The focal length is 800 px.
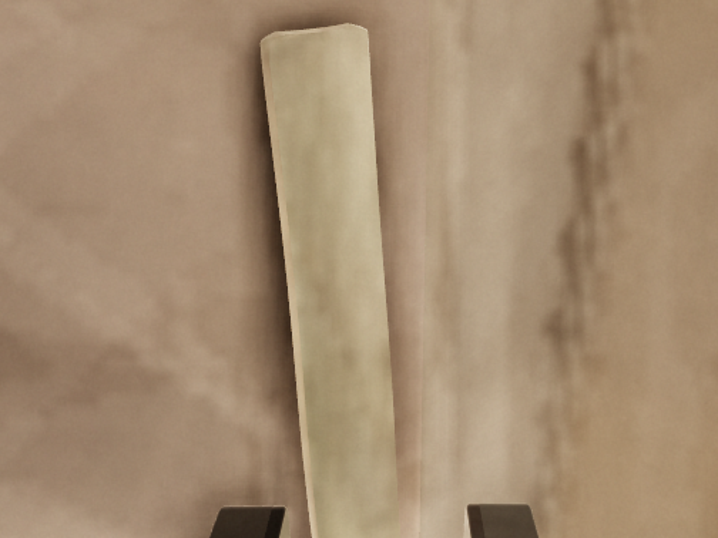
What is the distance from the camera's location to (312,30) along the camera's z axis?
0.211 feet

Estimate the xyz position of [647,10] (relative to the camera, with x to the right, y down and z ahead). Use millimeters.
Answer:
(28, -25, 76)

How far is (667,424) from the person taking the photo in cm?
9.2

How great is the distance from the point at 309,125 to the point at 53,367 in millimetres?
32

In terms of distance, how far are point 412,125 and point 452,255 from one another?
0.056ft

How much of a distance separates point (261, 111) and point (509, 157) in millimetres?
28

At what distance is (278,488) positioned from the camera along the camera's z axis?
91 millimetres

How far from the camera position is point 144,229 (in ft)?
0.230

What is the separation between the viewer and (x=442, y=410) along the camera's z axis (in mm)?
97

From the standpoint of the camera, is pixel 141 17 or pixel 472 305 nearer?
pixel 141 17

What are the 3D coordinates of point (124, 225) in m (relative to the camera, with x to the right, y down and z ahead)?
(-0.020, -0.004, 0.069)

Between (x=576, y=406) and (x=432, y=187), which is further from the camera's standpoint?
(x=576, y=406)

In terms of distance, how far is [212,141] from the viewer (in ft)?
0.225

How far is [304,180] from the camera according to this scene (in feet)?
0.224

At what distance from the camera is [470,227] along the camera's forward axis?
0.085 meters
